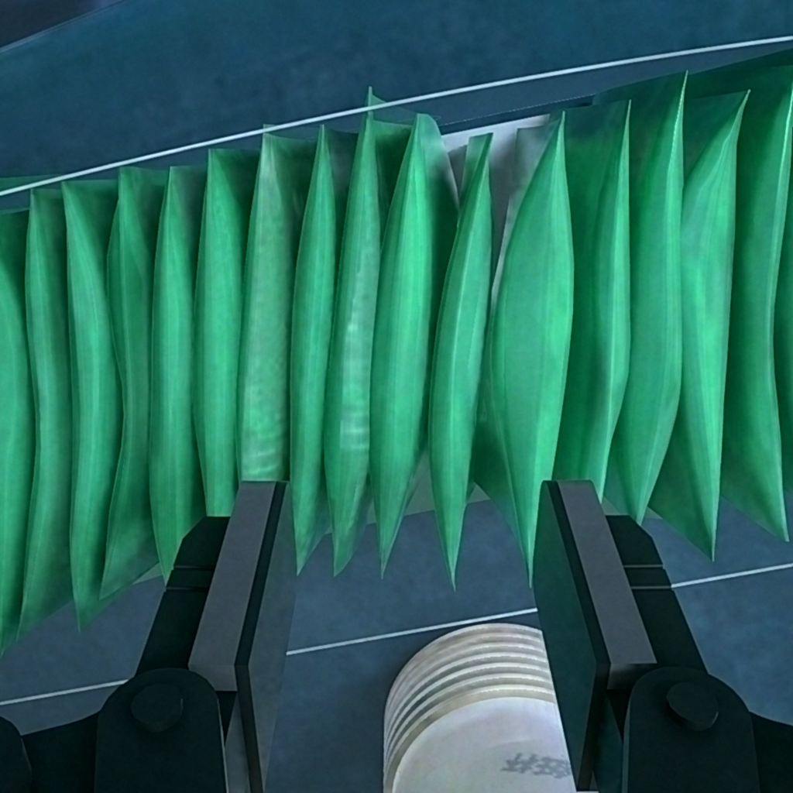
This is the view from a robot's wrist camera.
[request] If the gripper moves 0.03m in the direction it points, is it still short of the point at (84, 221), or not? Write 1 for yes and 0 for no.
[reply] 1
[request] If the gripper moves 0.04m in the direction it points, is it still short of the point at (773, 203), or not? Write 1 for yes and 0 for no.
[reply] 1
[request] If the gripper moves 0.3m in the direction it points, is it still short of the point at (399, 28), or not? Write 1 for yes and 0 for no.
[reply] 0
[request] Is the point at (773, 203) sitting left or right of the fingertips?
[reply] Right, as far as I can tell.
[request] pointing at the point at (399, 28): required horizontal and vertical move
[reply] Just 0.00m left and 0.05m up.
